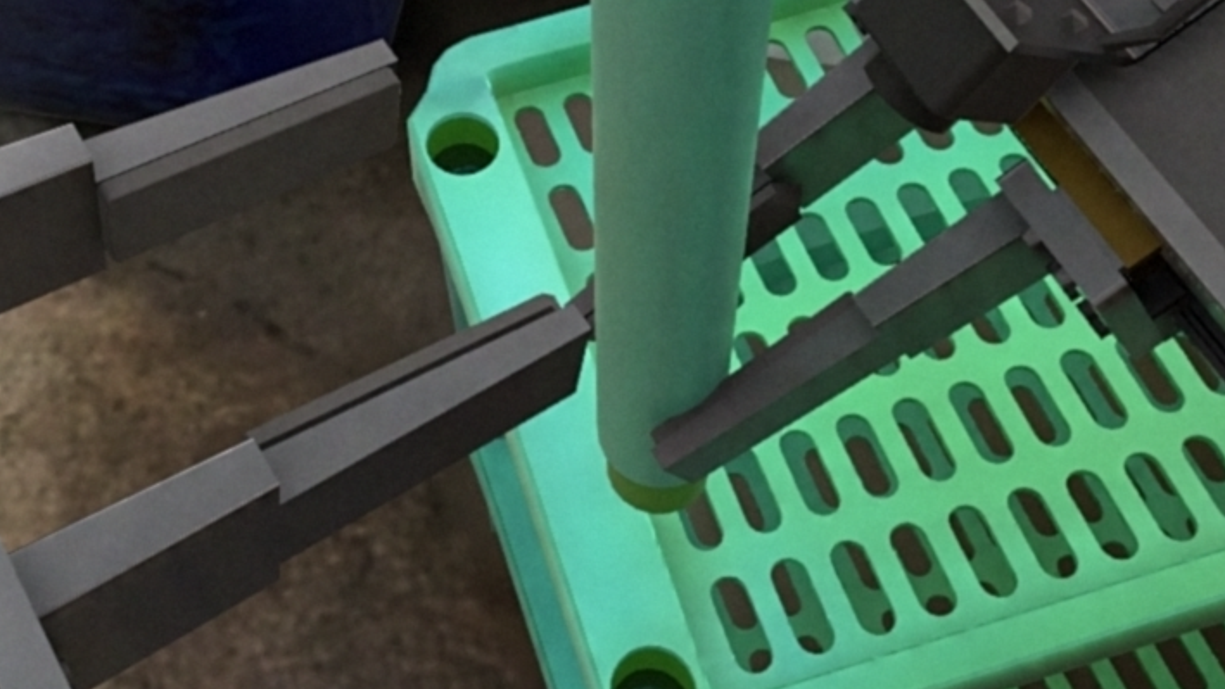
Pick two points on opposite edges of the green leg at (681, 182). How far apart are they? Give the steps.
Actual span ≈ 2.3 cm
Endpoints: (592, 182), (751, 182)
Apparent span = 751 - 592 = 159 px
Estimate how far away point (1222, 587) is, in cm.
46.6
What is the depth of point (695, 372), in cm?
31.1
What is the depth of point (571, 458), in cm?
49.6
